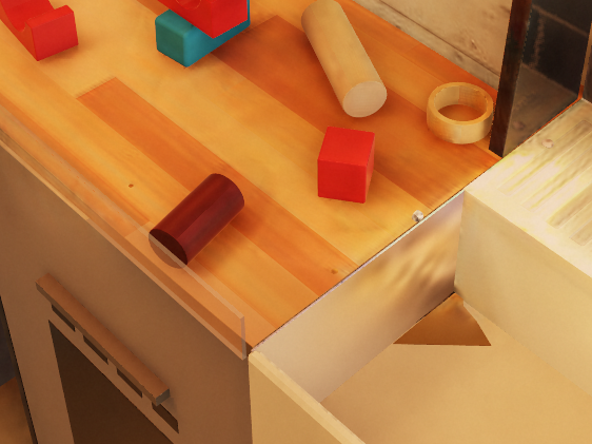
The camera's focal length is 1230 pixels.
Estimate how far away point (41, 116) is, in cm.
75.8
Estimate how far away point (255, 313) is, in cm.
64.6
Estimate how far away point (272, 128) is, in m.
0.76
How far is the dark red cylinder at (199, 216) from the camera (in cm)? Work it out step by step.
Actual size ≈ 2.7 cm
Opposite edges: (182, 199), (217, 234)
Size in the image = sqrt((217 - 182)^2 + (234 - 199)^2) = 49 px
Distance from the camera = focal length * actual size / size in the image = 1230 * 2.7 / 49 = 67.8 cm
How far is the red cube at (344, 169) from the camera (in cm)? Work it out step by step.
Actual size ≈ 4.2 cm
Opposite edges: (340, 200), (350, 128)
Size in the image = sqrt((350 - 340)^2 + (200 - 128)^2) = 73 px
Distance from the camera = focal length * actual size / size in the image = 1230 * 4.2 / 73 = 70.8 cm
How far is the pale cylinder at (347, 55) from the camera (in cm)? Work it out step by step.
Actual size ≈ 2.9 cm
Opposite edges: (322, 68), (363, 47)
Size in the image = sqrt((363 - 322)^2 + (68 - 47)^2) = 46 px
Distance from the camera = focal length * actual size / size in the image = 1230 * 2.9 / 46 = 77.5 cm
